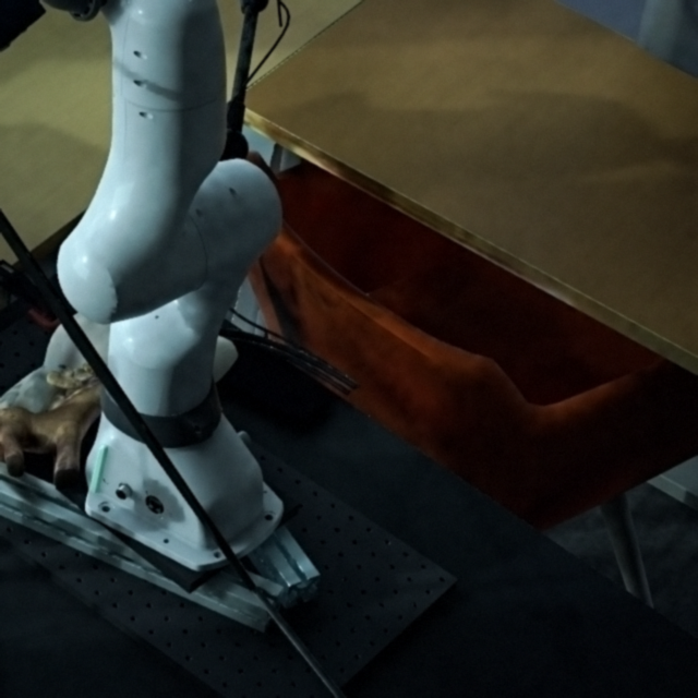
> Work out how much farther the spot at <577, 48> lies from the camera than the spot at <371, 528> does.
About 0.72 m.
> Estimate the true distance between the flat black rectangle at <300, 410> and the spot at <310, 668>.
Around 0.38 m, point to point.
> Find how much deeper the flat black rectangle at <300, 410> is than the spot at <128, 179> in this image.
About 0.50 m further away.
